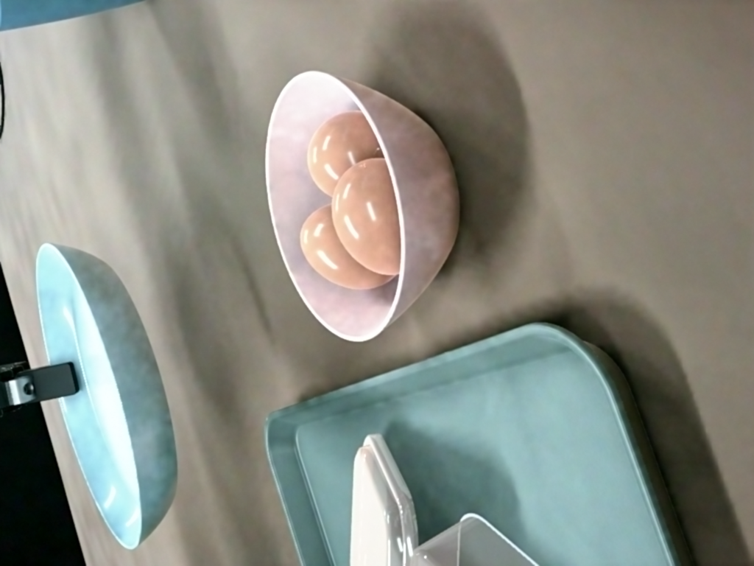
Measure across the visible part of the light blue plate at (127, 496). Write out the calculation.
Real size ≈ 16.3 cm
Edge pixels: (69, 246), (151, 533)
Size in pixels = √((151 − 69)² + (533 − 246)²) = 298 px
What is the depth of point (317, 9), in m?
0.438
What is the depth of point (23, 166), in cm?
122.4
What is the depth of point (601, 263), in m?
0.310
